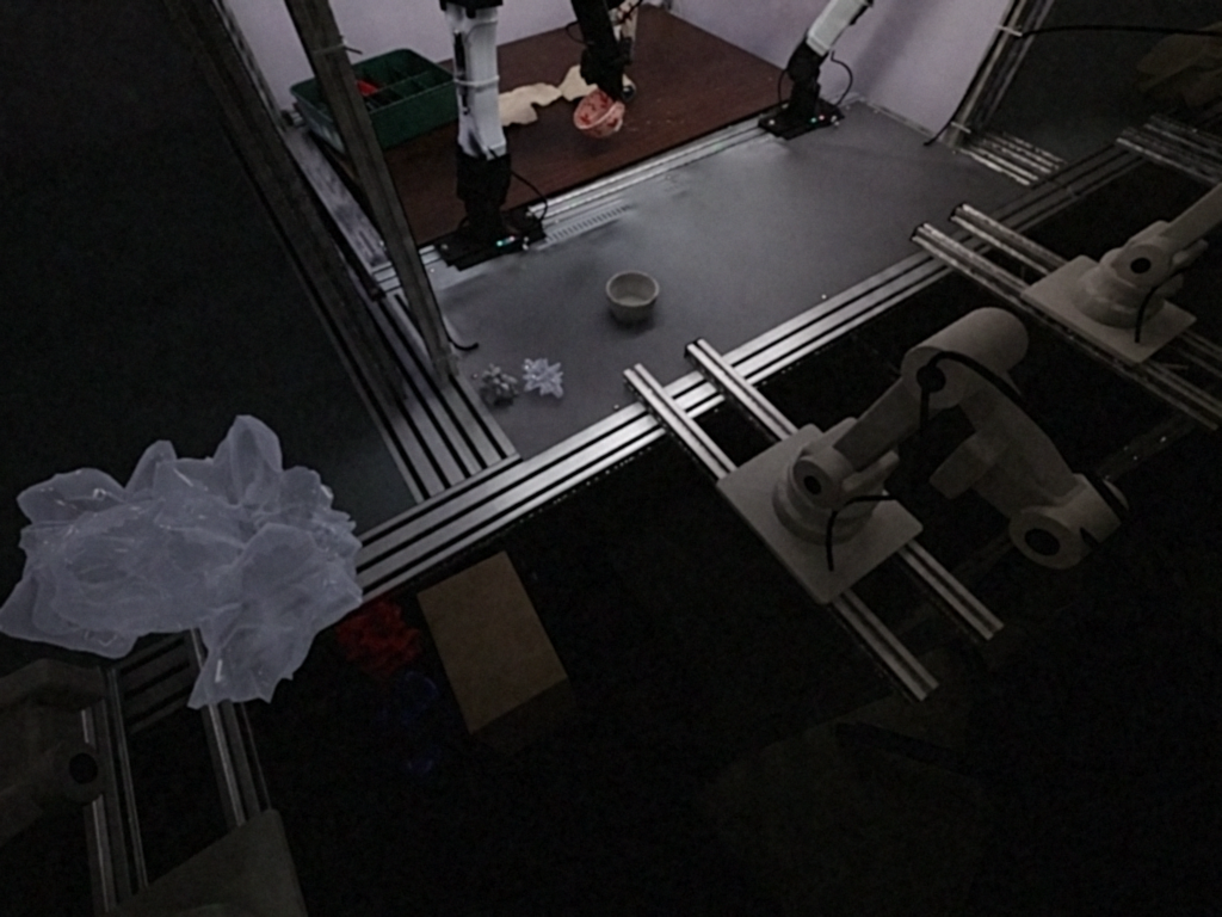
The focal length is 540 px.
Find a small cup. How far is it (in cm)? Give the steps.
Position in the image: (627, 302)
Edge pixels: (632, 271), (632, 323)
Span in pixels = 323 - 271 = 52 px
Actual span: about 8.9 cm
Depth = focal length * actual span / span in pixels = 540 * 8.9 / 52 = 92.4 cm
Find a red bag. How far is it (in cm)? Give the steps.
Position in the image: (378, 659)
Edge pixels: (355, 617), (410, 667)
Span in pixels = sqrt((410 - 355)^2 + (667 - 617)^2) = 74 px
Actual span: about 8.5 cm
Depth = focal length * actual span / span in pixels = 540 * 8.5 / 74 = 62.0 cm
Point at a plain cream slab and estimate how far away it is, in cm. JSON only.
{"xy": [510, 111], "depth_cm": 128.7}
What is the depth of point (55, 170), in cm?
116.4
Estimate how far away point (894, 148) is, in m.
1.185
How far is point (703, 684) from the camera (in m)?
1.303
